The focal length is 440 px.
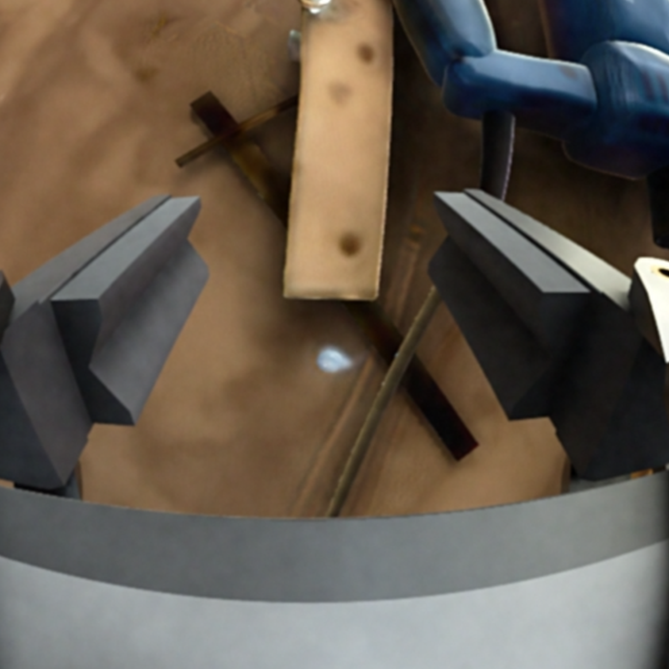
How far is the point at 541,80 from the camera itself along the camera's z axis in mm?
128

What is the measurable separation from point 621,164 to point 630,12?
65 millimetres

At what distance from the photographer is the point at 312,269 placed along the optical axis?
14.7 centimetres

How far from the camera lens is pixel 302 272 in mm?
147

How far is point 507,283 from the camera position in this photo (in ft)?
0.204

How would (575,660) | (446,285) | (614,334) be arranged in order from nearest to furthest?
(575,660) → (614,334) → (446,285)

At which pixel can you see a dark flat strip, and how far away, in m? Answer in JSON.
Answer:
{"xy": [462, 439], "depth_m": 0.171}

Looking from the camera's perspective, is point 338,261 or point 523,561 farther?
point 338,261

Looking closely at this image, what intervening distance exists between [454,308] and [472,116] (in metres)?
0.107

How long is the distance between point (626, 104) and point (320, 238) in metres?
0.125

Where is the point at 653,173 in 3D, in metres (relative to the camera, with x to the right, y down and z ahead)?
(0.138, -0.066, 0.143)

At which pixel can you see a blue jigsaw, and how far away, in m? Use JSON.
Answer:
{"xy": [604, 34], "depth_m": 0.118}

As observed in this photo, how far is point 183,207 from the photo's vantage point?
0.282 ft

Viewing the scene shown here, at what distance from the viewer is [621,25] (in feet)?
0.370

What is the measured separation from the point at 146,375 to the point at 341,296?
0.095 m

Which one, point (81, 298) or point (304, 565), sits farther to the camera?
point (81, 298)

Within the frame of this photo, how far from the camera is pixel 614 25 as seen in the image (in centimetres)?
11.4

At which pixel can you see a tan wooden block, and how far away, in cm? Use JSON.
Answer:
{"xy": [334, 56], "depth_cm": 14.0}

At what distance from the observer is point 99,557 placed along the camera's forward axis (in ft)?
0.061

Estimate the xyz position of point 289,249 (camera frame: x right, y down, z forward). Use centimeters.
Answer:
(-1.5, -2.9, 14.4)
